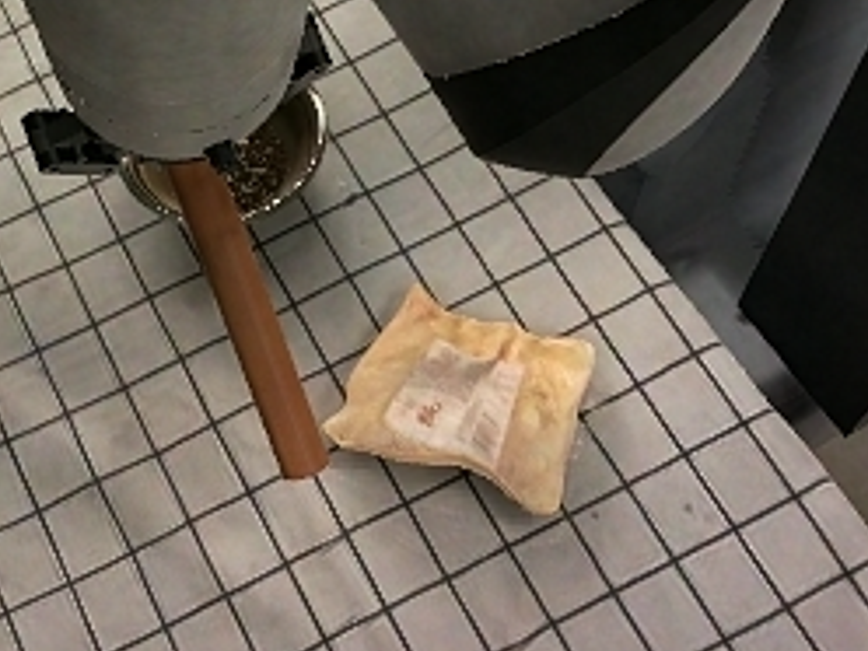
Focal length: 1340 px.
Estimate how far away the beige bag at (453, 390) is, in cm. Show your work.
True size ≈ 12.7 cm
Edge pixels: (360, 358), (573, 432)
Size in the image = √((573 - 360)² + (432 - 358)²) = 225 px
Depth = focal length × true size / size in the image = 1340 × 12.7 / 225 = 75.6 cm
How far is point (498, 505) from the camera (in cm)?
75.1
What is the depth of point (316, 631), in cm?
72.9
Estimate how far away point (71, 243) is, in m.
0.855
